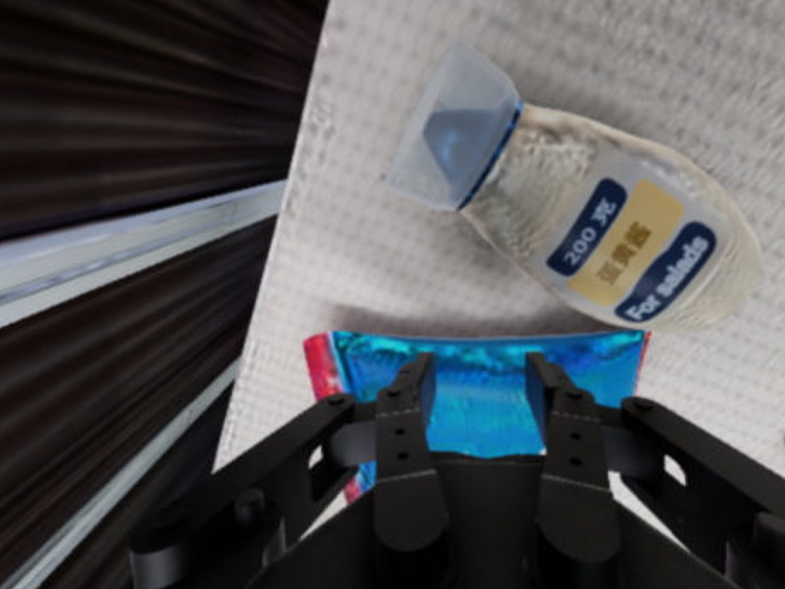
Distance between end-effector fingertips and the surface at (481, 411)? [centimetres]
=> Approx. 2.8 centimetres
Vertically, in the tool's frame, how far is it from the tool tip's line to the surface at (591, 388)? [centimetres]
=> 1.1 centimetres down
From the wrist camera, does the surface at (591, 388) show up left or right of the gripper?
=> Right
